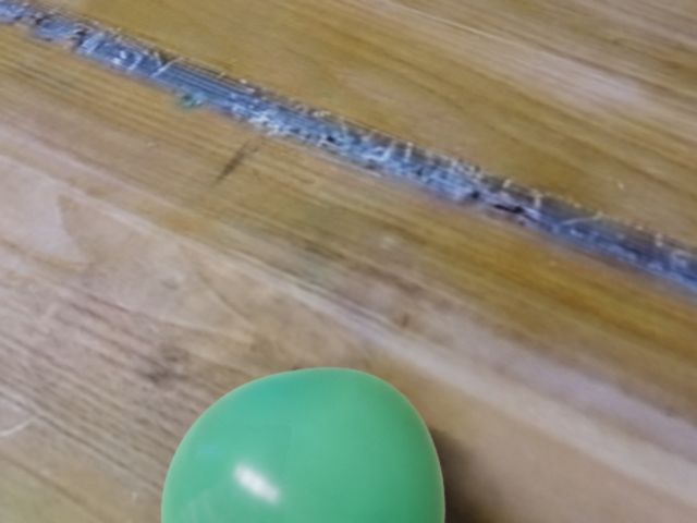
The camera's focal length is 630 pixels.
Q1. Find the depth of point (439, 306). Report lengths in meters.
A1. Looks like 0.232 m.

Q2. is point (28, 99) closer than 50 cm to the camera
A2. Yes

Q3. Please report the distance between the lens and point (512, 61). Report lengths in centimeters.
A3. Approximately 30.8 cm.

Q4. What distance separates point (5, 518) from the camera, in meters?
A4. It's roughly 0.189 m from the lens.

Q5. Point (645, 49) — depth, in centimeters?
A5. Around 31.5 cm.

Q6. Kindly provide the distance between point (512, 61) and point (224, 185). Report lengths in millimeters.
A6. Somewhere around 153 mm.

